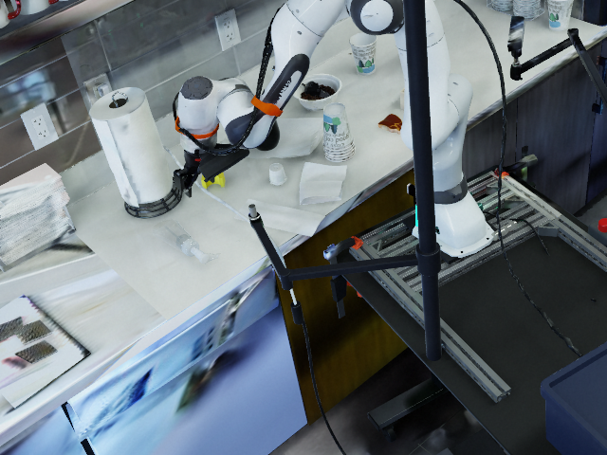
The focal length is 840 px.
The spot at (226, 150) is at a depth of 1.84 m.
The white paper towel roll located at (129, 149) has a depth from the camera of 2.15 m.
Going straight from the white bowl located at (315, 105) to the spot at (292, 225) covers 0.52 m.
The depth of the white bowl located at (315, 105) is 2.54 m.
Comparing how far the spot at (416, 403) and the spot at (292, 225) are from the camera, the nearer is the spot at (292, 225).
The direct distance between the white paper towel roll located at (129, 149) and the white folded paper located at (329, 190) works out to 0.53 m.
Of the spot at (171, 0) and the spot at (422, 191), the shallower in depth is the spot at (422, 191).
